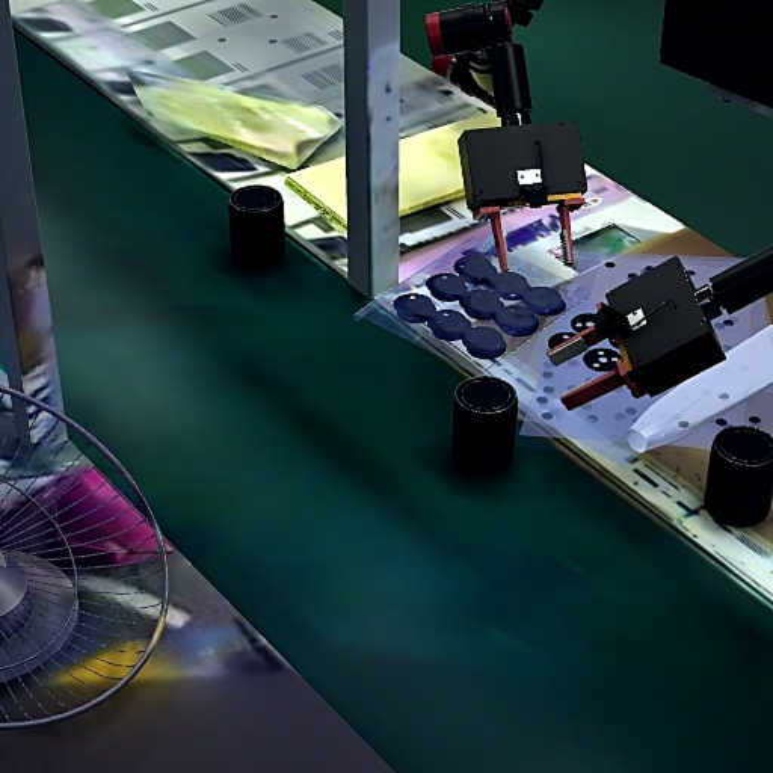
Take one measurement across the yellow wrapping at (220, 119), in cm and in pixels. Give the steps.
Physical size ~ 26.3 cm
Edges: (140, 102), (324, 141)
Size in pixels = sqrt((324 - 140)**2 + (141 - 102)**2) = 188 px
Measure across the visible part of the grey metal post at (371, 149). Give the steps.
Physical size ~ 6.3 cm
Edges: (346, 149), (400, 149)
Size in pixels = 400 - 346 = 54 px
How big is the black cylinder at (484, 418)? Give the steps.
Physical size ~ 10.5 cm
Edges: (484, 376), (484, 473)
Size in pixels = 473 - 376 = 97 px
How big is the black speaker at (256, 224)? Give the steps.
Physical size ~ 10.6 cm
Edges: (256, 184), (256, 268)
Size in pixels = 268 - 184 = 84 px
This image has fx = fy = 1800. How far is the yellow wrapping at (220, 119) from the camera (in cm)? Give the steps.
Depth = focal length * physical size / size in pixels = 1800 * 26.3 / 188 = 251.8 cm
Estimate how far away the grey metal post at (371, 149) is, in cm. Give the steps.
Depth = focal length * physical size / size in pixels = 1800 * 6.3 / 54 = 210.0 cm
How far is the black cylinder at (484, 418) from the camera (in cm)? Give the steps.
Depth = focal length * physical size / size in pixels = 1800 * 10.5 / 97 = 194.8 cm
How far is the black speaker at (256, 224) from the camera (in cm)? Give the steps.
Depth = focal length * physical size / size in pixels = 1800 * 10.6 / 84 = 227.1 cm
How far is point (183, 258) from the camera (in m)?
2.279
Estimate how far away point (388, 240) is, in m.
2.164
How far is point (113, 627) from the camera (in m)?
1.748
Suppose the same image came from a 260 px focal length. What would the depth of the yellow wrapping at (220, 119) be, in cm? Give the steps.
Depth = focal length * physical size / size in pixels = 260 * 26.3 / 188 = 36.4 cm
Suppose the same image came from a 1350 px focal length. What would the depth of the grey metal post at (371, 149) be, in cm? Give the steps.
Depth = focal length * physical size / size in pixels = 1350 * 6.3 / 54 = 157.5 cm
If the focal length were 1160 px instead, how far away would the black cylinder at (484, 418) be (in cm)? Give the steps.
Depth = focal length * physical size / size in pixels = 1160 * 10.5 / 97 = 125.6 cm
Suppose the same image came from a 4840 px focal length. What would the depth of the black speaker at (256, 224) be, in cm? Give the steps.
Depth = focal length * physical size / size in pixels = 4840 * 10.6 / 84 = 610.8 cm
